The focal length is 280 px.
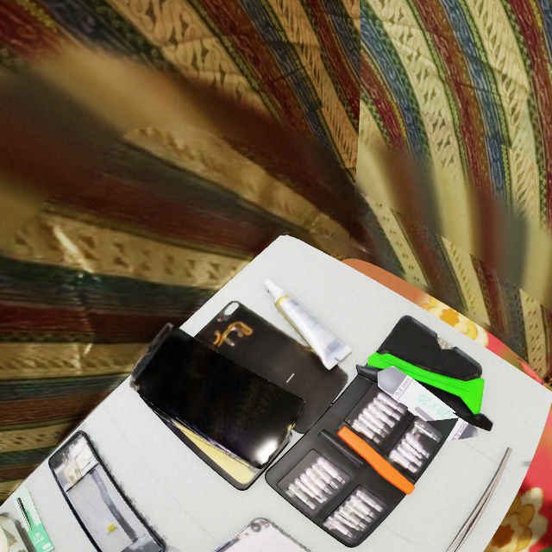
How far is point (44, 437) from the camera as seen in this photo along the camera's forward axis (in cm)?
18.7

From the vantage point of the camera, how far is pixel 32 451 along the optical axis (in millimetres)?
176

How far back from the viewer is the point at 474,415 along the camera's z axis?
186 millimetres

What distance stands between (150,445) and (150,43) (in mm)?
318

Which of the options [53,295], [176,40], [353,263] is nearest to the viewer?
[176,40]

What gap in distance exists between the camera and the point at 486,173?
267 mm

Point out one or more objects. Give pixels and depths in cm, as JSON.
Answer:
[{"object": "silver glue tube", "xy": [306, 329], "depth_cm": 24.9}, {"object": "black screwdriver bit case", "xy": [326, 500], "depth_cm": 16.4}, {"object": "flat pry blade", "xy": [403, 394], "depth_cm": 20.7}, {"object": "black screen", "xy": [241, 417], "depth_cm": 21.1}, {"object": "grey phone chassis", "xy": [87, 500], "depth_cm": 16.6}]

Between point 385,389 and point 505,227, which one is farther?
point 505,227

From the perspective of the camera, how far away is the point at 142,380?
237 mm

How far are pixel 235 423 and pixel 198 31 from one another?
0.303 meters

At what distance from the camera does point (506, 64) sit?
0.520ft

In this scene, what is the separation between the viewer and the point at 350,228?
50.9cm

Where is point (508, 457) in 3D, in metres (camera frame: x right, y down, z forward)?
(0.209, 0.163, 0.152)

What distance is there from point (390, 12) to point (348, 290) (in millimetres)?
337

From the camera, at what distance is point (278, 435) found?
20.0 centimetres

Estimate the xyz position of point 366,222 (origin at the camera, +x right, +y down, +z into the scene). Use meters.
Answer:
(0.164, -0.098, 0.487)

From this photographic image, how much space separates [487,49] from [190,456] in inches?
19.48

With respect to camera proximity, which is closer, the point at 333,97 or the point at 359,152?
the point at 333,97
